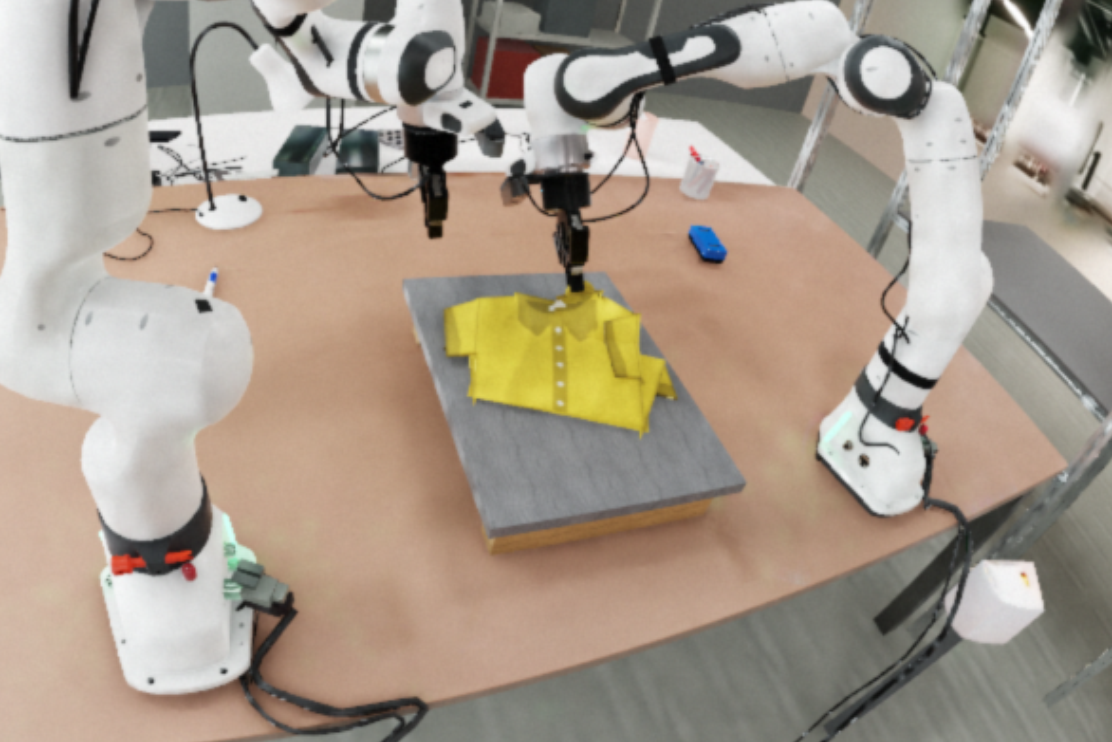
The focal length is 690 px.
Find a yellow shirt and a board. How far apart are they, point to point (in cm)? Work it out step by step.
Yellow shirt: pixel (574, 378), depth ≈ 95.2 cm
Board: pixel (556, 484), depth ≈ 82.3 cm
Difference in the image plane ≈ 13.4 cm
Depth difference = 95.2 − 82.3 = 12.9 cm
Total distance = √(difference in the image plane² + depth difference²) = √(13.4² + 12.9²) = 18.6 cm
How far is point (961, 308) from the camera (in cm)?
76.3
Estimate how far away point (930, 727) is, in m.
1.466
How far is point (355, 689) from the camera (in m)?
0.685
